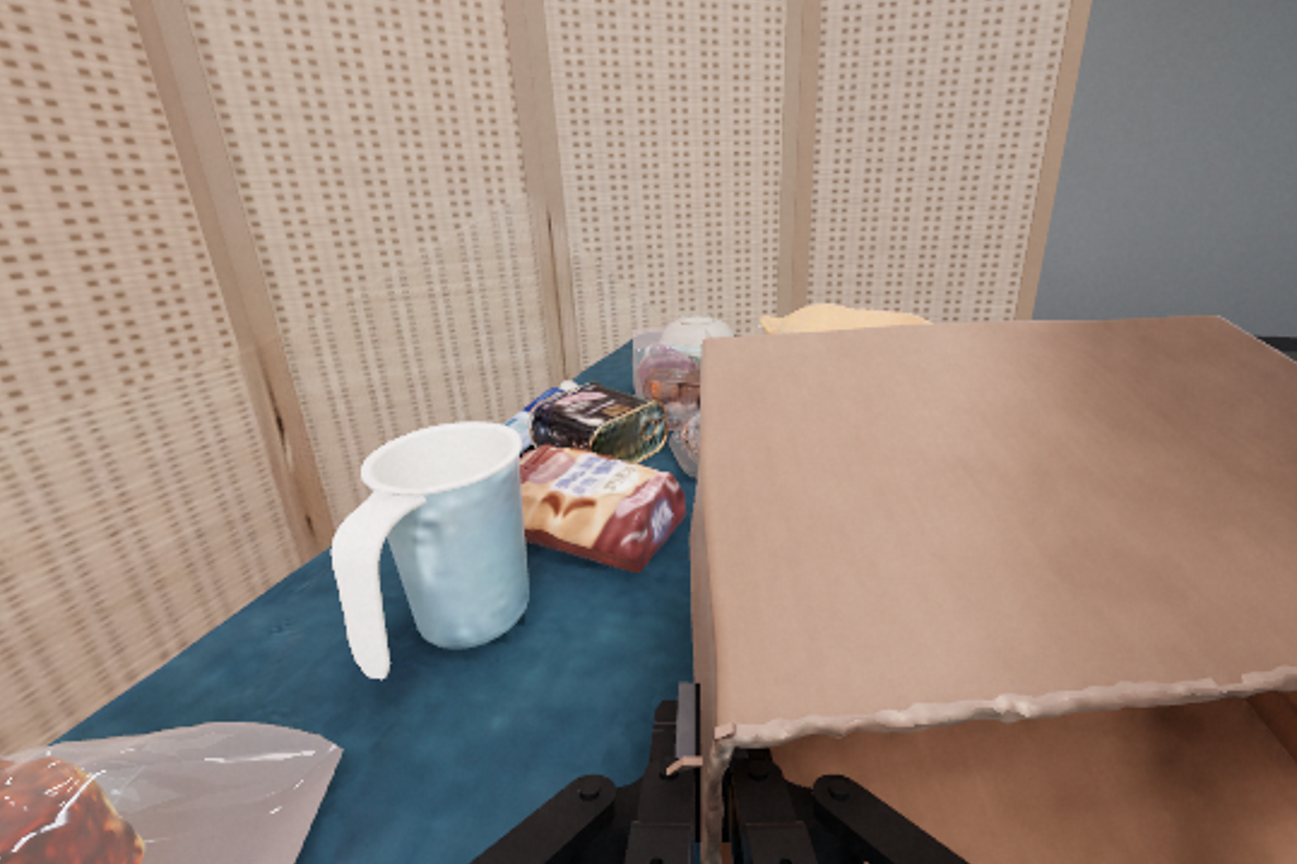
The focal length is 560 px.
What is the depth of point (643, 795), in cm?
12.8
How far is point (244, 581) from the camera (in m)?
0.923
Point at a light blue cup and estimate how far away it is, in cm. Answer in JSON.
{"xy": [436, 537], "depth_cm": 27.7}
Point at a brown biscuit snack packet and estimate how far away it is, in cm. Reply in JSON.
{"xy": [629, 496], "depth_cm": 37.1}
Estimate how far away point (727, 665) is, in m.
0.120
